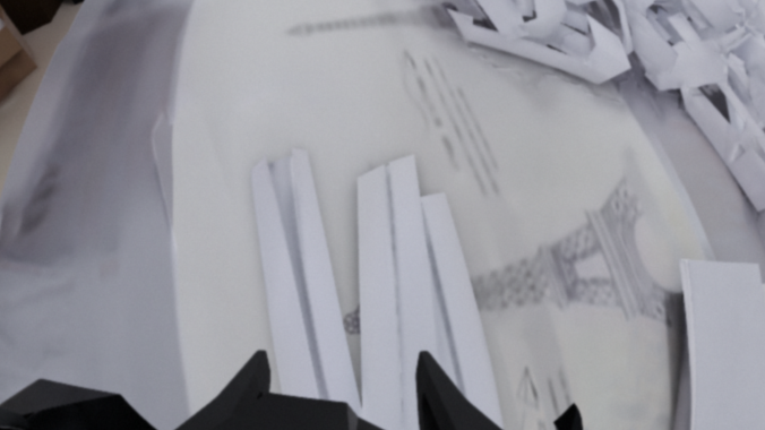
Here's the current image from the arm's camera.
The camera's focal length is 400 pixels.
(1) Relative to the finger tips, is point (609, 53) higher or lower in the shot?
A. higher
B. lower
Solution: A.
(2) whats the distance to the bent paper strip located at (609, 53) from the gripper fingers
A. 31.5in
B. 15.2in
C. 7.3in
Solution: B.
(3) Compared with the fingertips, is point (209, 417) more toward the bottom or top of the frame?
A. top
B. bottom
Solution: B.
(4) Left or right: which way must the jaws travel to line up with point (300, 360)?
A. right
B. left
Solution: B.
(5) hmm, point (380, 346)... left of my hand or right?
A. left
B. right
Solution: B.
